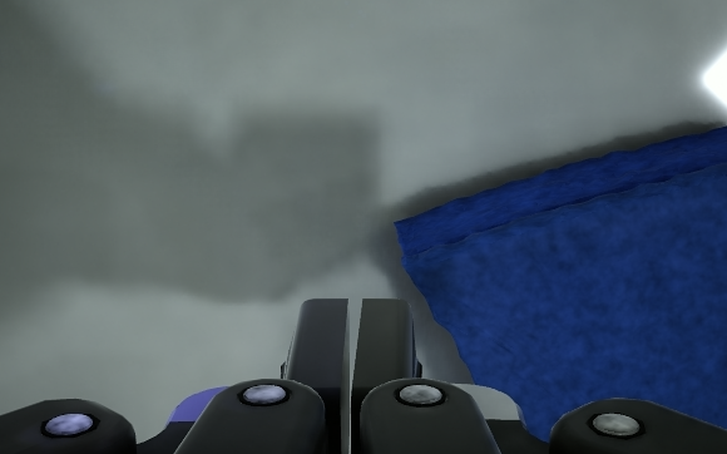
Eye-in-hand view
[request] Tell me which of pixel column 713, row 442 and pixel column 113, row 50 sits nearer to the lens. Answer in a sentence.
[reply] That would be pixel column 713, row 442.
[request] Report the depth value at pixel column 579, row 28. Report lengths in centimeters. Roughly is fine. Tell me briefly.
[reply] Estimated at 17 cm.
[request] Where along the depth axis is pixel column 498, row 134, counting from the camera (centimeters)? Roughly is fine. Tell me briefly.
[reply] Depth: 17 cm.
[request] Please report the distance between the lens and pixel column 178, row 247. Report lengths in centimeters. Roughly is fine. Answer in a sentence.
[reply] The depth is 18 cm.
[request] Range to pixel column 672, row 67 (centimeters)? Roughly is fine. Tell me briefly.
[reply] About 17 cm from the camera.
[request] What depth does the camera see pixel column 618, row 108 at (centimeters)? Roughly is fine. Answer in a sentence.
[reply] Its depth is about 17 cm.
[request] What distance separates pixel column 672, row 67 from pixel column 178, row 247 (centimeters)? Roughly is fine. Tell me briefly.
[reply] Estimated: 10 cm.
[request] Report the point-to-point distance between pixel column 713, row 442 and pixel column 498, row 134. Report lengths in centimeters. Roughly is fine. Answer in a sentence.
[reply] They're about 10 cm apart.
